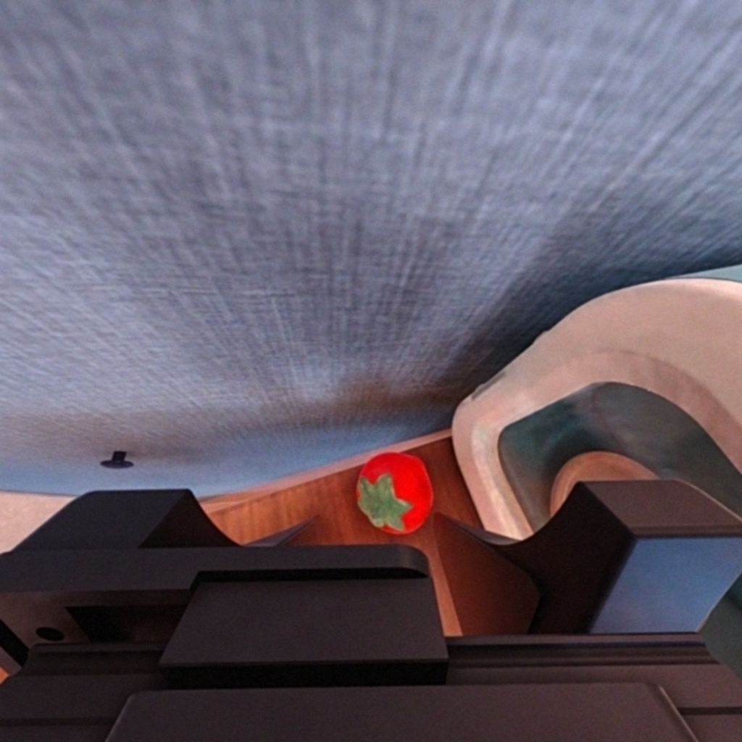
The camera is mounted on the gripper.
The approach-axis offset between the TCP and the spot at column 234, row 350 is 1.0 inches.
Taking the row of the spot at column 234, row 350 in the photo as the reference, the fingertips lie below it.
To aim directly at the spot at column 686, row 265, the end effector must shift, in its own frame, up.
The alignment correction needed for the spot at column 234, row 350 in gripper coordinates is 2.8 inches left and 3.4 inches up.
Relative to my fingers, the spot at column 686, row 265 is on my right.
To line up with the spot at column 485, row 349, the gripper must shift right.
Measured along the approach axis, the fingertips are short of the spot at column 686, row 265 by 0.6 inches.
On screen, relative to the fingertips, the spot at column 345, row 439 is higher.
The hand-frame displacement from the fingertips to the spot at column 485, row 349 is 2.5 inches right, 3.1 inches up and 1.9 inches forward.
